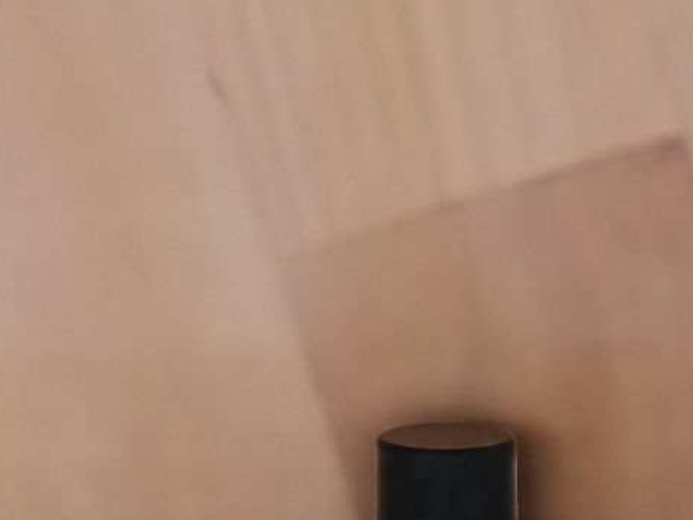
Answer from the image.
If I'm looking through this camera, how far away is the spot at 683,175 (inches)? Roughly 6.7 inches
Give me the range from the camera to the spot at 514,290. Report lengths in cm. Roughly 17.1 centimeters
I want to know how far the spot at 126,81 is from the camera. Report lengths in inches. Roughly 6.7 inches
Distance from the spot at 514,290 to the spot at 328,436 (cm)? Roughly 2.7 centimeters
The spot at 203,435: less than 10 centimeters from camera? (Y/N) N
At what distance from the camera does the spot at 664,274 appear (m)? Roughly 0.170 meters
